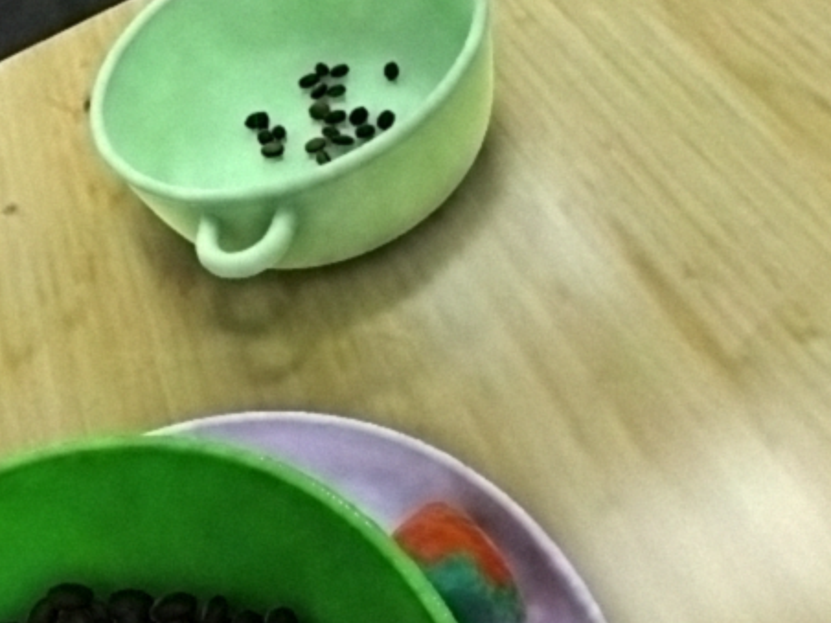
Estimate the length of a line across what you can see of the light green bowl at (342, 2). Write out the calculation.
Real size ≈ 14.1 cm
Edge pixels: (107, 163), (490, 35)
Apparent size = √((490 − 107)² + (163 − 35)²) = 404 px
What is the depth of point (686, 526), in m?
0.261
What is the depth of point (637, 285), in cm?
31.0
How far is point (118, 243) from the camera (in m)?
0.387
